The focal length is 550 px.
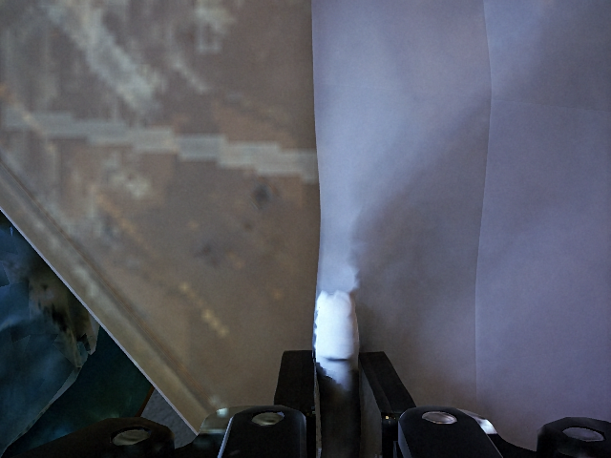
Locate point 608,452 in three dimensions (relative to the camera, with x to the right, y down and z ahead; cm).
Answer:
(3.8, 2.8, 6.9)

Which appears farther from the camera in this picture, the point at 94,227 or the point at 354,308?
the point at 94,227

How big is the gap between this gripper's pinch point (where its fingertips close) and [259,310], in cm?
5.0

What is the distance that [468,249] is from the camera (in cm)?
14.4

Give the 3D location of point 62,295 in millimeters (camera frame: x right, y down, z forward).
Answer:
(-111, 30, 248)

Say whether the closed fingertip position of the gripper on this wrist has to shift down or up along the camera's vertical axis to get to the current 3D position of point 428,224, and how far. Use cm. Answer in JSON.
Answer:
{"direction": "up", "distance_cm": 3.9}

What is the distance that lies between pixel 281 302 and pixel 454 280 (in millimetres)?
54

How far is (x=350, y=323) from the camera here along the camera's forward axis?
0.114 meters

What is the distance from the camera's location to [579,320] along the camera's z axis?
0.161m

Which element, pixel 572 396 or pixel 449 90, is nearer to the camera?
pixel 449 90

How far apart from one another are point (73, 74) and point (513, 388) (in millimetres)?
158

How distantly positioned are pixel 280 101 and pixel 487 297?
0.082 metres

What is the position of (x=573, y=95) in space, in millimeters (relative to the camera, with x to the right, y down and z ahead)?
(75, -37, 153)

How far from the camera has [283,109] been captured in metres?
0.165

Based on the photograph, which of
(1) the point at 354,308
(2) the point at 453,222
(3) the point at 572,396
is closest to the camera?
(1) the point at 354,308

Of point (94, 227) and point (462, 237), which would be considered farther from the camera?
point (94, 227)

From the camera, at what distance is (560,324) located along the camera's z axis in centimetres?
15.8

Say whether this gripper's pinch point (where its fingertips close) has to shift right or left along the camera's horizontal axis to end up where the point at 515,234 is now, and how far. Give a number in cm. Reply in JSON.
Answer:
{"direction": "right", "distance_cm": 5.1}

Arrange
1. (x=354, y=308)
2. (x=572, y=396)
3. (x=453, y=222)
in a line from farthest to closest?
(x=572, y=396)
(x=453, y=222)
(x=354, y=308)

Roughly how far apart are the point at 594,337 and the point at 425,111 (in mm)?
89

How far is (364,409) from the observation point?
10.7 cm

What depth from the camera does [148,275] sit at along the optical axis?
168 millimetres

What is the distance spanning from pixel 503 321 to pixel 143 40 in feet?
0.435

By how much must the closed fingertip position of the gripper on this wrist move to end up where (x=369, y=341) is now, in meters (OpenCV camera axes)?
(0.008, -0.012, 0.002)

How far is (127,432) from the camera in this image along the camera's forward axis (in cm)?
7.5

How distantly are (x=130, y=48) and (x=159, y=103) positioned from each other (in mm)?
19

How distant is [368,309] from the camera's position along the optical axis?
125mm
